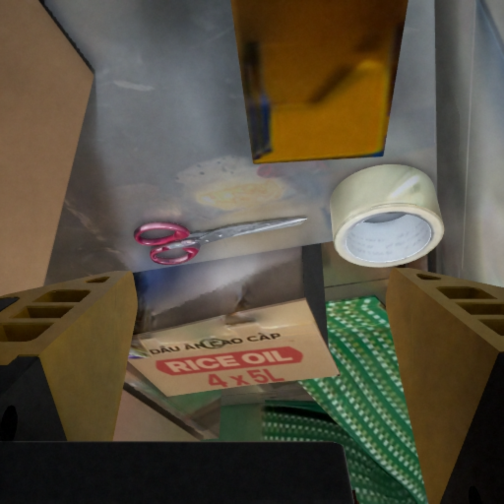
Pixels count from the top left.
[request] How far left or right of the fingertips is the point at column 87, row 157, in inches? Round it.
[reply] Left 6 inches
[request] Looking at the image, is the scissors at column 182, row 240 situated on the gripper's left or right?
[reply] Left
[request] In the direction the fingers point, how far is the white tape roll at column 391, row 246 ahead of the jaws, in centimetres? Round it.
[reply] Around 29 centimetres
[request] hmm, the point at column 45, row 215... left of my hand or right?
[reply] Left
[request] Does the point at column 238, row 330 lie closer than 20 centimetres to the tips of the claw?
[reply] Nope
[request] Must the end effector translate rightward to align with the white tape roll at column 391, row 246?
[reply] Yep
